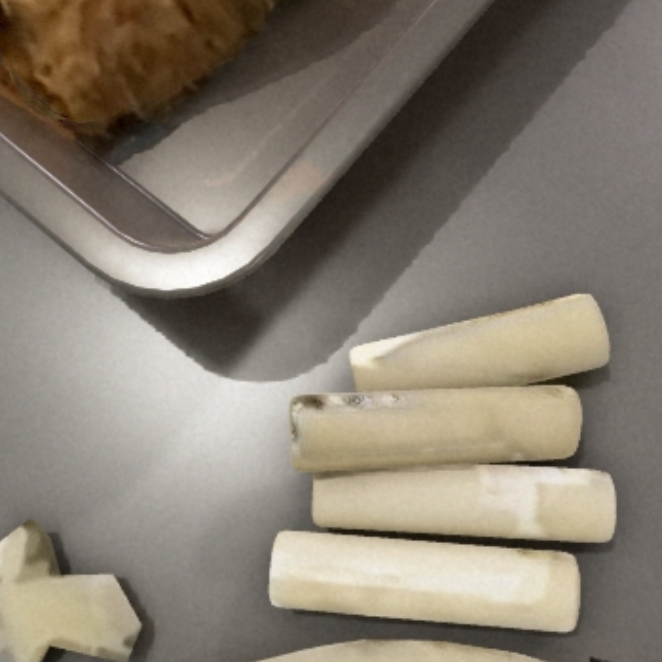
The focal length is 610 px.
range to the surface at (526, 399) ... 158 millimeters
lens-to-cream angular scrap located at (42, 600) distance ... 165 millimeters
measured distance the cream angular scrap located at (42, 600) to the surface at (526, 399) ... 144 millimeters
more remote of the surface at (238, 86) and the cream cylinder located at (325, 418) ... The surface at (238, 86)
